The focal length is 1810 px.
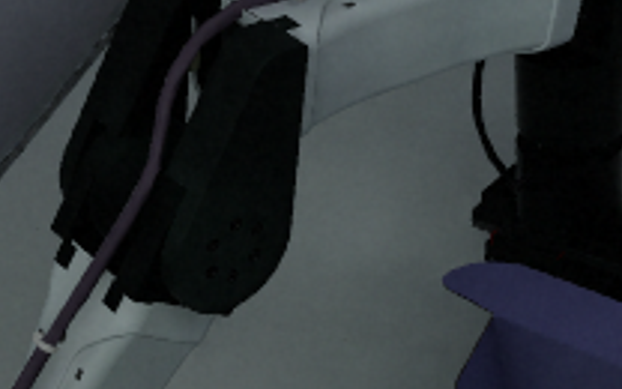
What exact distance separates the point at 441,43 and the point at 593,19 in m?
0.096

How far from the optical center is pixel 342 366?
1118 mm

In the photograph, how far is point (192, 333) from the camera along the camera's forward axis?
2.613 feet

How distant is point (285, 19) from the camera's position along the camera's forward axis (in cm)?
76.1

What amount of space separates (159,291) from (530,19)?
22.2cm

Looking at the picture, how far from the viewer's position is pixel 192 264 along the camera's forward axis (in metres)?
0.757

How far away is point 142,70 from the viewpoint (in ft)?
2.538

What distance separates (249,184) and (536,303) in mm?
239

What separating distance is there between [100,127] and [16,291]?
438 mm

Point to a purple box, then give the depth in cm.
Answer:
(578, 378), 93.1 cm

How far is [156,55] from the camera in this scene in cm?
79.7

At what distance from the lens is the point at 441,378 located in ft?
3.606

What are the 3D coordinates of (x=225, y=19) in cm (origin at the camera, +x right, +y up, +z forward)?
(-3.6, 7.4, 76.4)

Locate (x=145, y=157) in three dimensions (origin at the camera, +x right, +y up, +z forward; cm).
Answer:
(-7.1, 1.6, 77.7)

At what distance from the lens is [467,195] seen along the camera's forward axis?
3.964 ft
